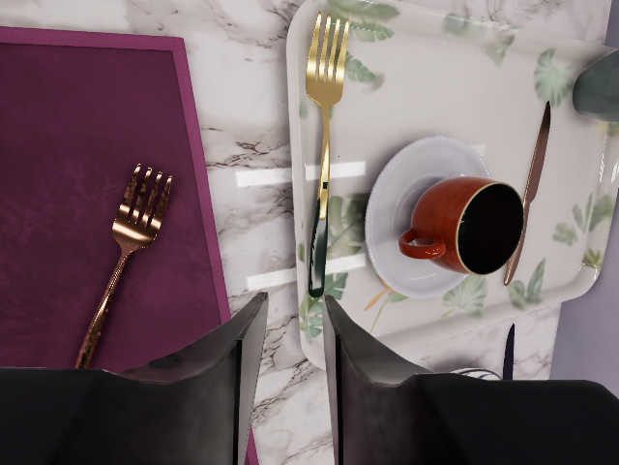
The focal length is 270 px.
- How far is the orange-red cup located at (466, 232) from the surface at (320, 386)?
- 21.2 cm
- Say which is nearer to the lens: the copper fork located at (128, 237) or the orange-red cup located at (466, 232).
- the copper fork
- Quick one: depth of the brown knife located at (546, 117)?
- 30.4 cm
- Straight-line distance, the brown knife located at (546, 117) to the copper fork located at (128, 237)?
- 43.1 cm
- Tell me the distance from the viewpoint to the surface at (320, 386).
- 27.2 cm
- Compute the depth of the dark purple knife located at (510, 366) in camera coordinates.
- 37.9 cm
